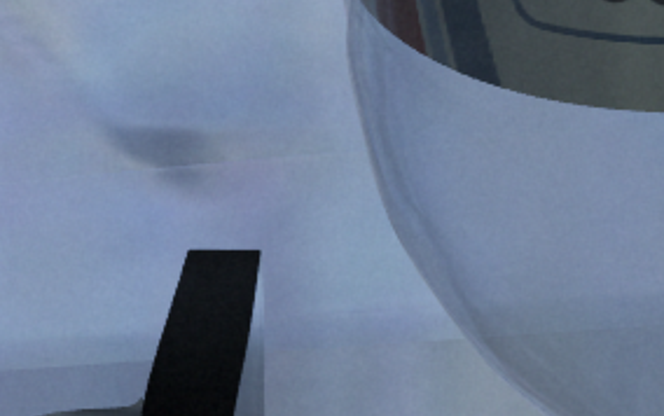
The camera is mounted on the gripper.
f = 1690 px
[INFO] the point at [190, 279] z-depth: 14.9 centimetres
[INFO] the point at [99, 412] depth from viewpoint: 13.2 centimetres
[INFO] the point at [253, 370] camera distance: 14.5 centimetres
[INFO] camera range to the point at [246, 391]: 13.7 centimetres
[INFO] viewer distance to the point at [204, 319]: 14.1 centimetres
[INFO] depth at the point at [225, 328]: 13.9 centimetres
